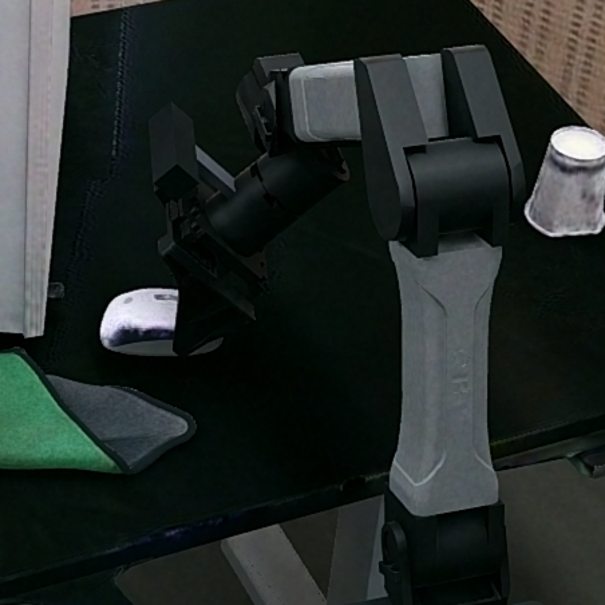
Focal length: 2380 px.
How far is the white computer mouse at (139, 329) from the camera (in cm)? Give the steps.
Actual span ≈ 5.4 cm
Edge pixels: (139, 290), (139, 355)
Span in pixels = 355 − 290 = 65 px
Distance from the camera = focal length × actual span / span in pixels = 2380 × 5.4 / 65 = 197.7 cm
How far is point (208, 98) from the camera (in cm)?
227.9
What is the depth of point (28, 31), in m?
1.751
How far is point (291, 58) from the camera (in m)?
1.896
